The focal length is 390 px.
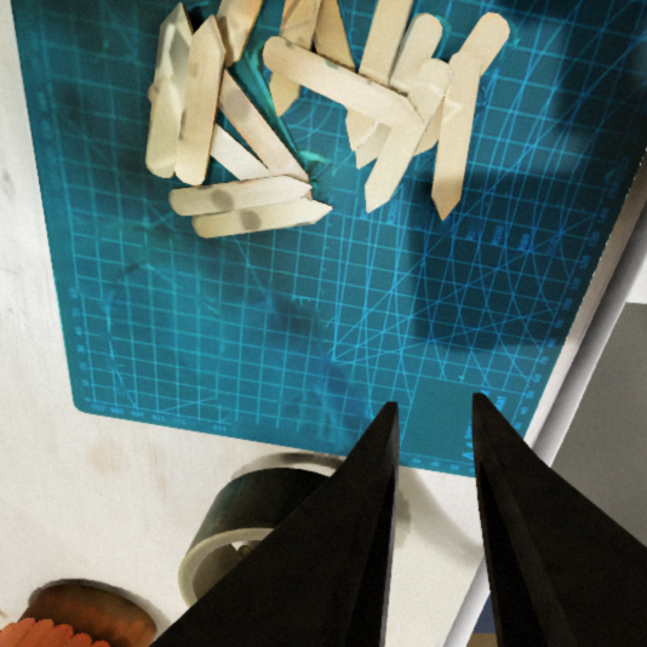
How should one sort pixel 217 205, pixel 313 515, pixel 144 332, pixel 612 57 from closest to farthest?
pixel 313 515 → pixel 612 57 → pixel 217 205 → pixel 144 332

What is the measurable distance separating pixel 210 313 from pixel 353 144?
0.10m

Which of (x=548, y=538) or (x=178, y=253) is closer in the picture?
(x=548, y=538)

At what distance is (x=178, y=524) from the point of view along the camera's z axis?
293 mm

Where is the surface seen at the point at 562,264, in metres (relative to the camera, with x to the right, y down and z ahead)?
(0.099, -0.025, 0.141)

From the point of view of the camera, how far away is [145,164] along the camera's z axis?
16.1 cm

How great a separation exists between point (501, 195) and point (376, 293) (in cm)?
6.7

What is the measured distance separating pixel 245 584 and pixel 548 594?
0.04 metres

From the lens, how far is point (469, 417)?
196mm

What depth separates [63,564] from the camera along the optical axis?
0.34 metres

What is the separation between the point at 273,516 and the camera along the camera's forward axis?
21.1cm

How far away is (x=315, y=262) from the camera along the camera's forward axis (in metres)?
0.17

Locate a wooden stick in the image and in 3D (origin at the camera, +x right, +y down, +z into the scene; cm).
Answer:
(422,97), at (3.4, -7.8, 11.5)

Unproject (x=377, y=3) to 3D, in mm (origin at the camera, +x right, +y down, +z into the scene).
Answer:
(17, -104, 106)

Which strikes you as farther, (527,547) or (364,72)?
(364,72)

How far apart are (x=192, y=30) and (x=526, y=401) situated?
203mm

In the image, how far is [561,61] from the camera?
101mm

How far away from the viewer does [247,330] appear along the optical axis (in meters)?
0.20
